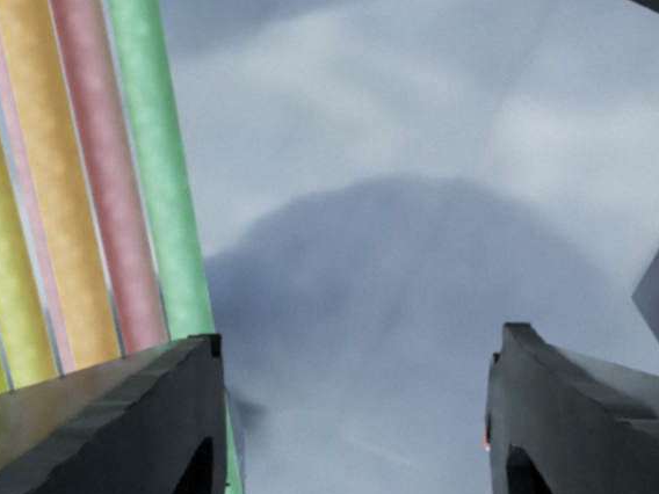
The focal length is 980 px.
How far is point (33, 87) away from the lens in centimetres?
11.3

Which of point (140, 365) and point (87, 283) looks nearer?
point (140, 365)

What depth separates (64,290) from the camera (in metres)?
0.122

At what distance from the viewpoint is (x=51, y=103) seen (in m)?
0.114

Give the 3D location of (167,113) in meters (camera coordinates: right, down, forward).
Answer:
(-0.020, -0.016, 0.120)

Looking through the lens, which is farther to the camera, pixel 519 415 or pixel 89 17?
pixel 89 17

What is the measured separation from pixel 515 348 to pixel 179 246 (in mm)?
53

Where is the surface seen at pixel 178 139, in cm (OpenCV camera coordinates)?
(-1.9, -1.3, 12.2)

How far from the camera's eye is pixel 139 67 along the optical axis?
117 millimetres

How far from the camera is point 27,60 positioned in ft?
0.366

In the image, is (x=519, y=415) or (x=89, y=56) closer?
(x=519, y=415)

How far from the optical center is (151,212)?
0.125 m

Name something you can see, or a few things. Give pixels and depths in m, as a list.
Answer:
- pink rod (103, 103): 0.119 m
- green rod (159, 136): 0.120 m
- orange rod (46, 164): 0.116 m

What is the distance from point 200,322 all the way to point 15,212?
28 mm

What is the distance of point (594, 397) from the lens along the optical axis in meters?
0.063

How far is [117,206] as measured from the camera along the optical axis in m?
0.124

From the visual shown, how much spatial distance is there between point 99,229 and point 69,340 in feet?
0.048
